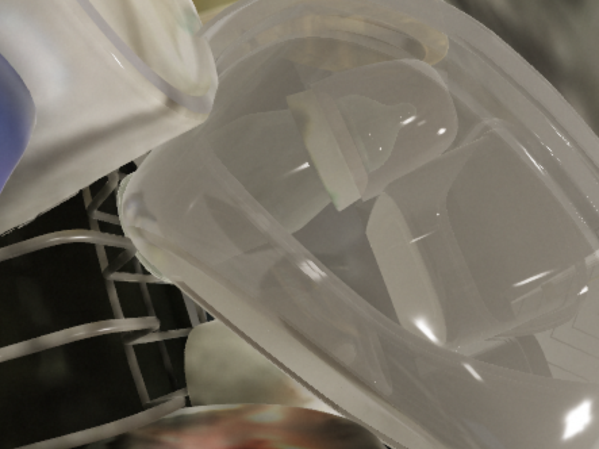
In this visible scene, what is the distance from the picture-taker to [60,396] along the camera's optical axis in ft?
0.680

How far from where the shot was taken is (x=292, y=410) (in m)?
0.175

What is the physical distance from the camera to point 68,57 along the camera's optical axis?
0.053 metres

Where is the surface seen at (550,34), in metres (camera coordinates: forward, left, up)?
(0.318, -0.194, 0.144)

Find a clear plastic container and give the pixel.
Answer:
(518, 234)

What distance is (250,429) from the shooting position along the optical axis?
0.506 feet

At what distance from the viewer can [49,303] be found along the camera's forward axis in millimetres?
229

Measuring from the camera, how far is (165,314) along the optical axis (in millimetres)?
350

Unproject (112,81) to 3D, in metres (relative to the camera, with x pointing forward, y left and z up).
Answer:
(0.058, 0.024, 0.019)

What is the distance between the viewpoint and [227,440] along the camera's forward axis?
0.144 m

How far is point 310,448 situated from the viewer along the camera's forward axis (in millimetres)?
136
